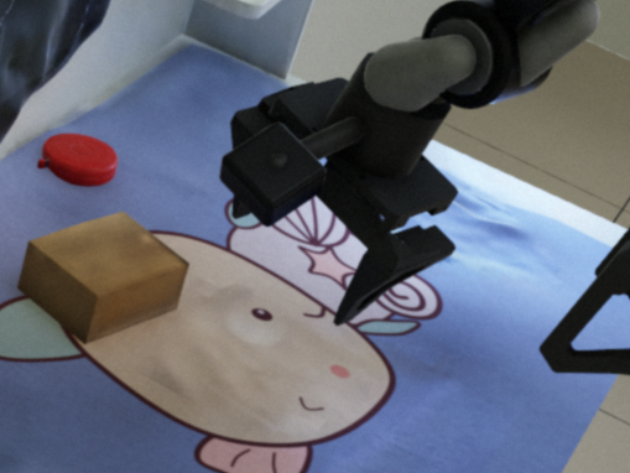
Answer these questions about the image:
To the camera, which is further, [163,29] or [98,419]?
[163,29]

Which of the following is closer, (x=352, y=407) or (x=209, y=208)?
(x=352, y=407)

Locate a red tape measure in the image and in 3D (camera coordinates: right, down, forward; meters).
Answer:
(69, 149), at (-0.166, -0.059, 1.420)

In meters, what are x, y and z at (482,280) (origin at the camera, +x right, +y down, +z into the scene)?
(0.118, 0.031, 1.480)

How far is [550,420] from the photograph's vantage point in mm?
1351

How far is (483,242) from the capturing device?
152.8 cm

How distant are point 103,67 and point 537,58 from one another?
0.502 metres

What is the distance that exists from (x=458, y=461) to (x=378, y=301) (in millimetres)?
167

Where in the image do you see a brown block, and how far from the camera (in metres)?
(83, 292), 1.250 metres

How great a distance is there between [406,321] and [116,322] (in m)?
0.220

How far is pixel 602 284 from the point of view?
3.088 ft

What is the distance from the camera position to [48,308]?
1.271 metres

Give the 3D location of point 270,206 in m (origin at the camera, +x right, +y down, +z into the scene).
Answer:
(-0.023, -0.016, 1.099)

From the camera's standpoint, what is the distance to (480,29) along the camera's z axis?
1.091m

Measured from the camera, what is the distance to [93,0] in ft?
4.586

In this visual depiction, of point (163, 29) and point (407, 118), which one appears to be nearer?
point (407, 118)

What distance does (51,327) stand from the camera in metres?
1.264

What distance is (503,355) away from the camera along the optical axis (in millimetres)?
1402

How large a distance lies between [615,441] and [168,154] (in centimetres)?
140.5
